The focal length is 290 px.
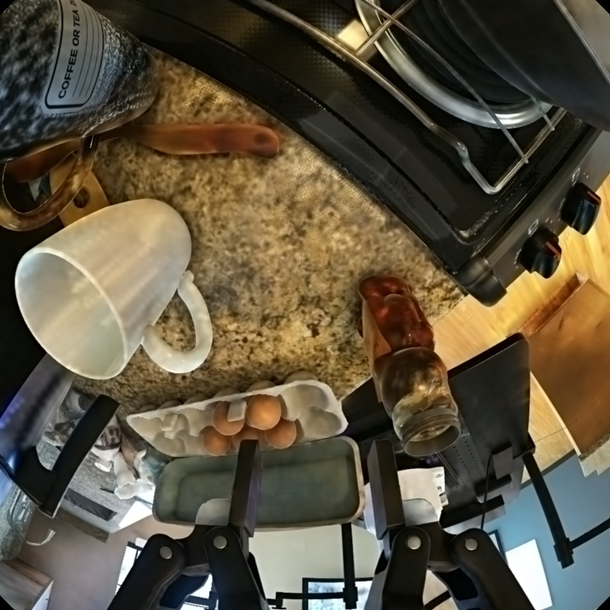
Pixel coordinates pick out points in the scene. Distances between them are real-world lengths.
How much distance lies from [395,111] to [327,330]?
0.645ft

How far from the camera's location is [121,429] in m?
0.39

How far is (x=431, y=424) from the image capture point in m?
0.13

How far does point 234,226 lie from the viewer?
22.0cm

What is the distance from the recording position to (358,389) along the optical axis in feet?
1.90

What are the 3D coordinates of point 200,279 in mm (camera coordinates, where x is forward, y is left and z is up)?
(246, 93, 22)

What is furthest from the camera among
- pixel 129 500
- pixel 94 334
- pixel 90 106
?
pixel 129 500

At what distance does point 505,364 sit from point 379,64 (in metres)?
0.43

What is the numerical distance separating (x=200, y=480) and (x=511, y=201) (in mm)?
501

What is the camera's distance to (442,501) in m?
0.41

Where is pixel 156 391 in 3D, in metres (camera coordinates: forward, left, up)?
(0.331, 0.192, -0.112)

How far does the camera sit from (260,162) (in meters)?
0.19

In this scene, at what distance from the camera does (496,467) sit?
22.16 inches

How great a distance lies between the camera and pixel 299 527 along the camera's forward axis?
23.9 cm

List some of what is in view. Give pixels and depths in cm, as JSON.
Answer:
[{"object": "stove knob", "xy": [535, 260], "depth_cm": 21.1}, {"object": "wire rack", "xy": [358, 62], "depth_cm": 13.1}, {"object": "wooden turner", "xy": [216, 142], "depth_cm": 17.7}, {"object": "egg", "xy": [265, 417], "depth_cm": 27.3}, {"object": "white mug", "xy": [132, 256], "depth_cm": 13.6}]

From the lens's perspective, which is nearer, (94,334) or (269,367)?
(94,334)

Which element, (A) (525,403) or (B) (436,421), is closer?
(B) (436,421)

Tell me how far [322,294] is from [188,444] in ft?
0.98
